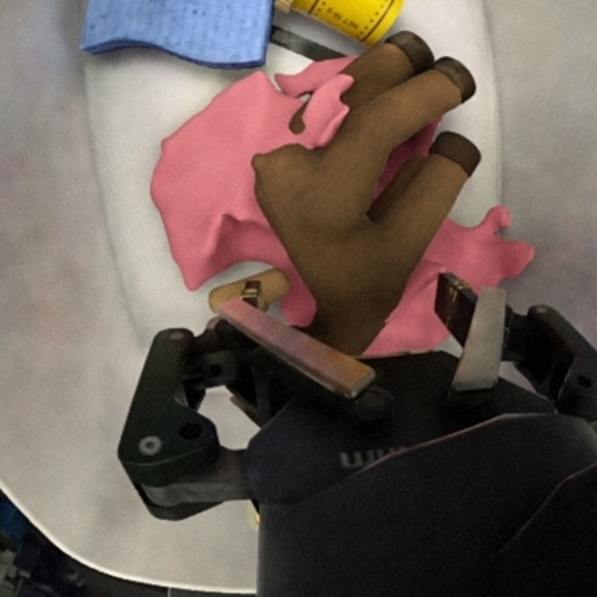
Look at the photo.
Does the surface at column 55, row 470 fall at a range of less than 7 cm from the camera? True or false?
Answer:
False
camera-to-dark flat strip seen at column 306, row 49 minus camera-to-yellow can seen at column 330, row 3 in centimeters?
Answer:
Around 3.7 cm
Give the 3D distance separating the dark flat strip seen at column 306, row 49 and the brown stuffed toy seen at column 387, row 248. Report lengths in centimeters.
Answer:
Around 12.4 cm
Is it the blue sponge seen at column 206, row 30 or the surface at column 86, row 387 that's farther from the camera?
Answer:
The surface at column 86, row 387
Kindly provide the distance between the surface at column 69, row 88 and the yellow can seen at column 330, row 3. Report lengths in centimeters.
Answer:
Around 15.5 cm
